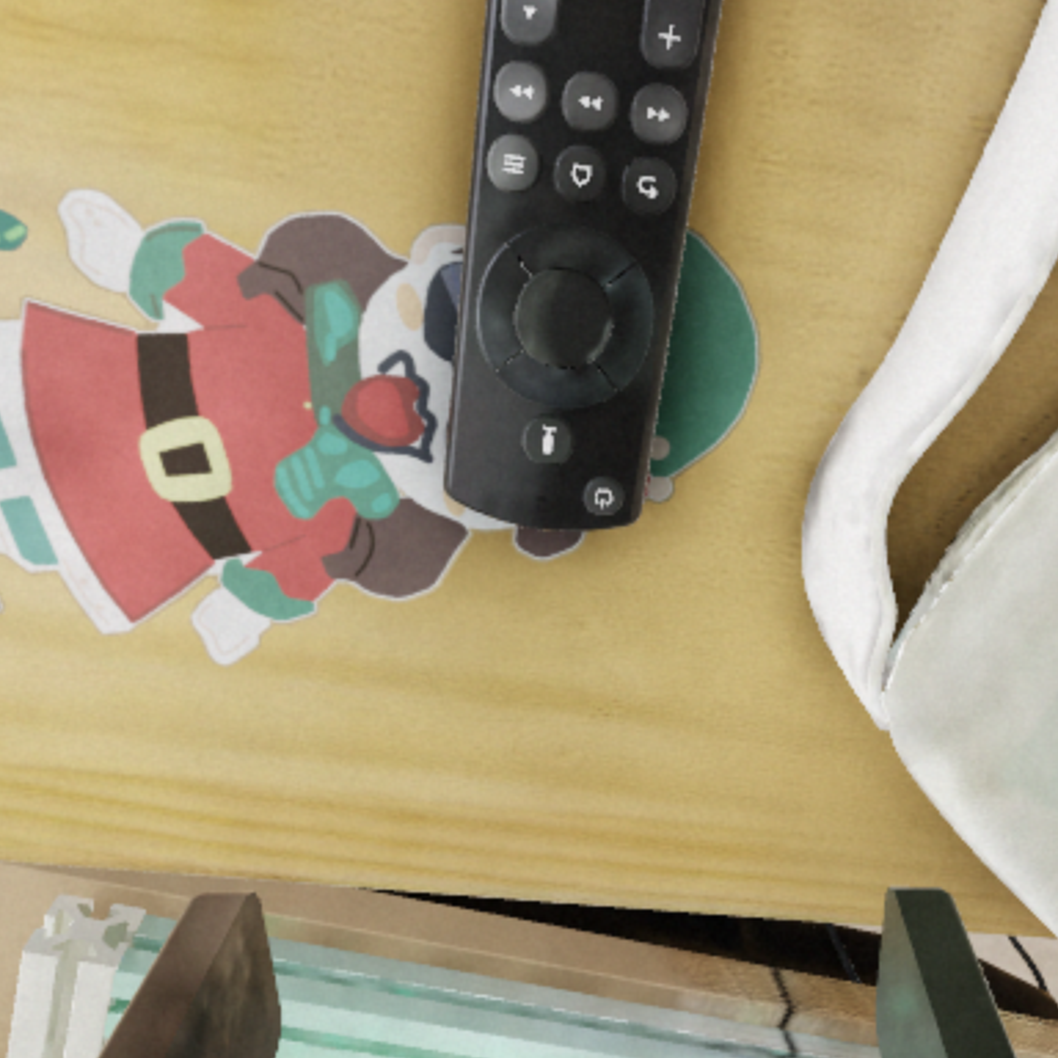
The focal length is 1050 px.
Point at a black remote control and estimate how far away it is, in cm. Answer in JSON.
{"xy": [568, 125], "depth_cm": 16.7}
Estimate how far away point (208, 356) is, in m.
0.189
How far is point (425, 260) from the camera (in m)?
0.187
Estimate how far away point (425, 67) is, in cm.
17.5
